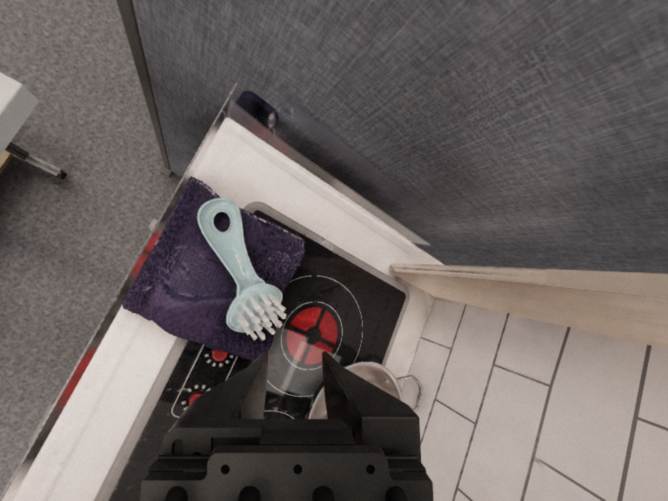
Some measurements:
Estimate the camera's range to point <563, 317>. (Unit: centimetres) No need to be exact. Digits only.
21
How far away does the light blue brush at <247, 302> sit from the point where this was shot? (Unit: centimetres) No need to be exact. Digits only.
17
Would you say point <401, 409> or point <298, 70> is farther from the camera?
point <298, 70>
How far is point <563, 317> located from point <405, 114>? (Unit: centimetres) No need to be exact. Digits only.
20
What is the distance between the camera and point <642, 143>? (Unit: centimetres) No need to be exact. Digits only.
21
Estimate depth: point <434, 298>. (Unit: centimetres) No need to be exact. Digits only.
32
What is the distance between the camera and point <405, 114>? (Unit: centimetres) No need to be exact. Digits only.
25
Looking at this photo, what's the depth of point <653, 405>? (Unit: centimetres) No need to be exact. Digits only.
18
